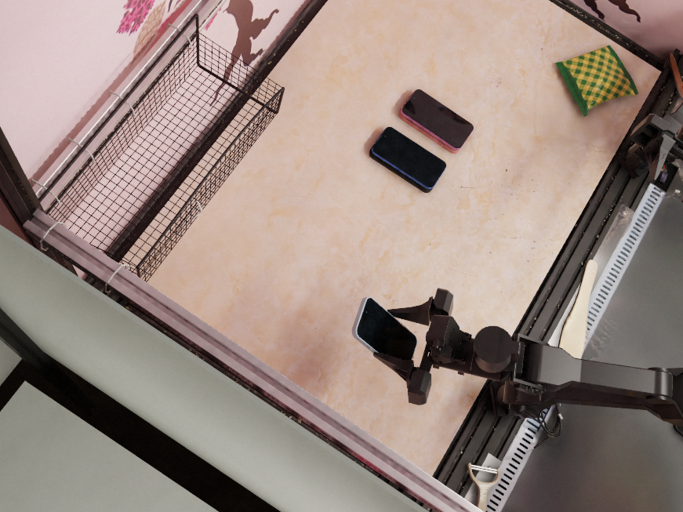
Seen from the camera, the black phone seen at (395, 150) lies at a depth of 160 centimetres.
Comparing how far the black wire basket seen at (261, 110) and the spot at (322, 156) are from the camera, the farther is the spot at (322, 156).
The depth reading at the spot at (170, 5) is 114 centimetres.
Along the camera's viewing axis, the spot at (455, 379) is 149 centimetres out.
